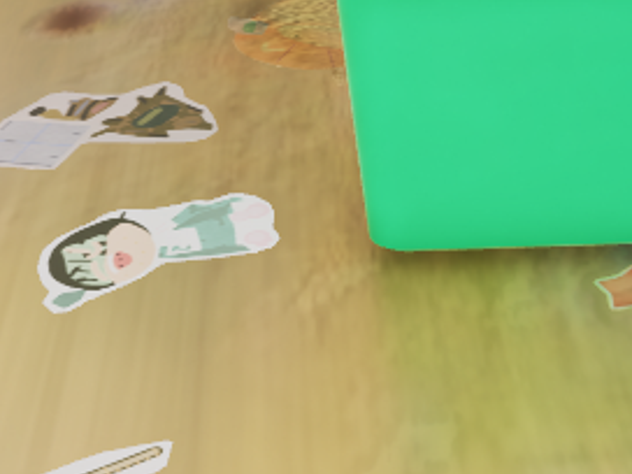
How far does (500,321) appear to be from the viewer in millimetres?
316

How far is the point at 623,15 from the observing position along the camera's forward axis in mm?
300

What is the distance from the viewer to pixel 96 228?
36.8 centimetres

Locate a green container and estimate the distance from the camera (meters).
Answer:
(563, 36), 0.304 meters

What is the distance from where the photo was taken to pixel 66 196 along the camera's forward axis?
384mm

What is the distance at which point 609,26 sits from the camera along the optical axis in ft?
0.990

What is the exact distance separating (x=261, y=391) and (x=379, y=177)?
2.32 inches

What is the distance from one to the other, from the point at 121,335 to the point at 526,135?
102 millimetres

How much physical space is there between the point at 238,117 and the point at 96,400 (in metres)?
0.128

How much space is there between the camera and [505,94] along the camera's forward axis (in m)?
0.313

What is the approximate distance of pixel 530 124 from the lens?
0.317 m

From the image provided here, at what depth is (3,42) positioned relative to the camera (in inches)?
18.73

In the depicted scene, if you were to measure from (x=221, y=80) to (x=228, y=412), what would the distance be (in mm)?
159

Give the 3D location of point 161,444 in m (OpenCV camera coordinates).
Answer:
(-0.032, 0.043, 0.293)

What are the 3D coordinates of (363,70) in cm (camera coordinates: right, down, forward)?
(1.0, -3.6, 31.4)
